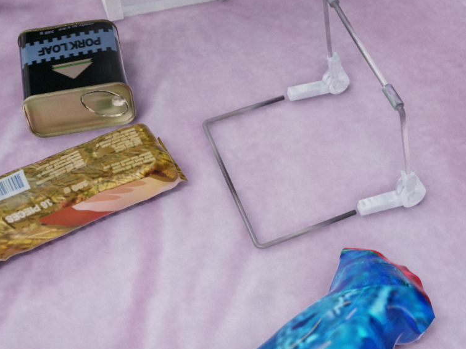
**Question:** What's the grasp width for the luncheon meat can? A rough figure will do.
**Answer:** 9 cm

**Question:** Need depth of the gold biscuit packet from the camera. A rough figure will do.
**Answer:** 53 cm

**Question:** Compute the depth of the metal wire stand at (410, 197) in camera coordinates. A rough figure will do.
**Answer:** 59 cm

